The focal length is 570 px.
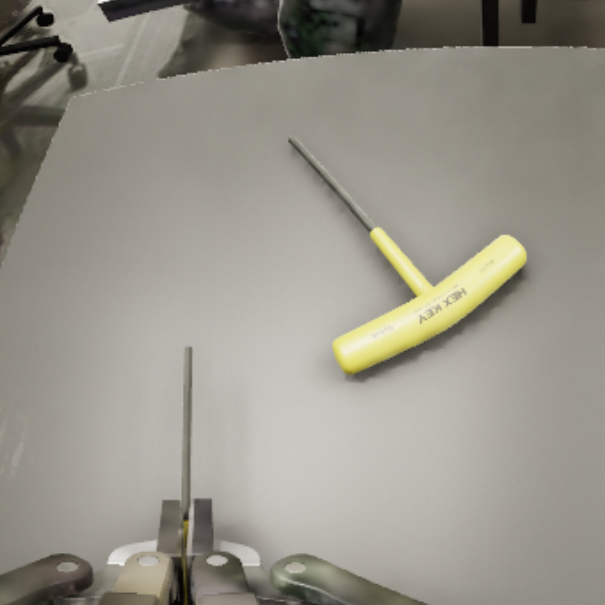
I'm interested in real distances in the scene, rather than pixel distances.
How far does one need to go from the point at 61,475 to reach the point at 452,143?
21.6 cm

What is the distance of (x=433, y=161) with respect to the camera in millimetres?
236

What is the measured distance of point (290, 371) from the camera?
20.5 cm

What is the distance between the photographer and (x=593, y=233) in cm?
20.5

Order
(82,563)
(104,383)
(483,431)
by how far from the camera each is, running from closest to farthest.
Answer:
(82,563) < (483,431) < (104,383)

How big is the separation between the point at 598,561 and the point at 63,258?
0.257 metres

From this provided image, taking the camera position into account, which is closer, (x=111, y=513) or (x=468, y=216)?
(x=111, y=513)

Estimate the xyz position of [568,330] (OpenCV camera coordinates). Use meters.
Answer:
(0.097, 0.009, 0.190)

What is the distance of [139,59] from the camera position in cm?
158.2

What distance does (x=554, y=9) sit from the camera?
1.325 m

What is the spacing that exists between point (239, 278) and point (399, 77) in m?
0.131

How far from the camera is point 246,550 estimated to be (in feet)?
0.461

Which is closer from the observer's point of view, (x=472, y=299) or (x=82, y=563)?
(x=82, y=563)

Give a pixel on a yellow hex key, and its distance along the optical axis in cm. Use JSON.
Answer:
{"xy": [465, 296], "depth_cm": 19.1}

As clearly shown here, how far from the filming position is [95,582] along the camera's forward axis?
11.6 cm

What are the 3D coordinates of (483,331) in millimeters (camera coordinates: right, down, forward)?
(65, 10, 197)

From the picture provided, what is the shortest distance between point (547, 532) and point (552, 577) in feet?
0.048

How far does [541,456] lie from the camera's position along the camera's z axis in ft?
0.566
